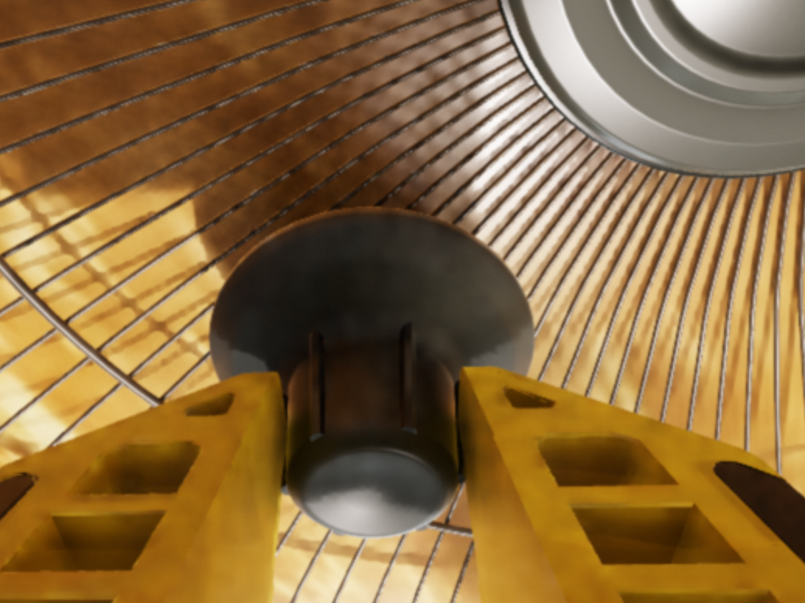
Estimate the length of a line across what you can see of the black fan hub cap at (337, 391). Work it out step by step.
Actual span ≈ 4.6 cm
Edge pixels: (281, 488), (439, 219)
Span in the image = √((439 - 281)² + (488 - 219)²) = 312 px
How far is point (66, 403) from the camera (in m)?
0.165
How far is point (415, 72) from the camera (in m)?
0.117
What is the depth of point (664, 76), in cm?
11.4
